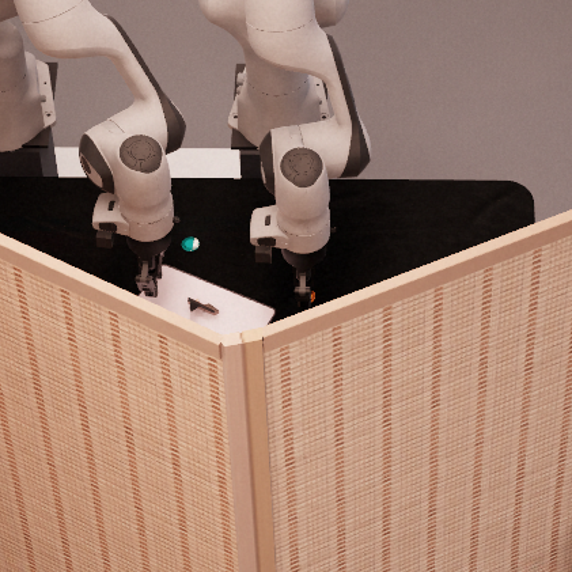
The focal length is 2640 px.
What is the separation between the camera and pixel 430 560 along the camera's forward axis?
12.552ft

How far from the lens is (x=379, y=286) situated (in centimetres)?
326.4

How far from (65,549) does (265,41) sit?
0.87m

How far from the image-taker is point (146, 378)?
11.098 ft

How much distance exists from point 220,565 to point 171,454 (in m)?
0.24

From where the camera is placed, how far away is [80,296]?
3319 mm

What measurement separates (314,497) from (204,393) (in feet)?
1.01

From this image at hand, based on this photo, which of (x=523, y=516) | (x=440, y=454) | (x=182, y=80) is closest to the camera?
(x=440, y=454)

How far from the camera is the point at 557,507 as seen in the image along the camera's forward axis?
12.707 ft

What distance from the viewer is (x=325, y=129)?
431.2 centimetres

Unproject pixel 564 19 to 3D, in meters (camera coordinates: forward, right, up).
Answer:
(5.912, 0.625, 0.597)

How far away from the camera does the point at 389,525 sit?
3700 millimetres

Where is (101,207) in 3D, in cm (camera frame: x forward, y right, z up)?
(432.3, -30.2, 12.9)

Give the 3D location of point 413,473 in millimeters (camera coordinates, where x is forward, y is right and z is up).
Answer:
(3624, 175, -257)

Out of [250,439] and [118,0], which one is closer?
[250,439]

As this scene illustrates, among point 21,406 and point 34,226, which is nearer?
point 21,406

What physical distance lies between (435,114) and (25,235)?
1.39 m

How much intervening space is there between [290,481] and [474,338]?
0.31 m

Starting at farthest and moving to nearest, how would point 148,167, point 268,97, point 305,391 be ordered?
point 268,97, point 148,167, point 305,391

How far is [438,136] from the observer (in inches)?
224.89

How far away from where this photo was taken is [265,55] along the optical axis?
4.19 meters

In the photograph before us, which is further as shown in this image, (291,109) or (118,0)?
(118,0)

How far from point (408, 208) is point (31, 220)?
26.12 inches
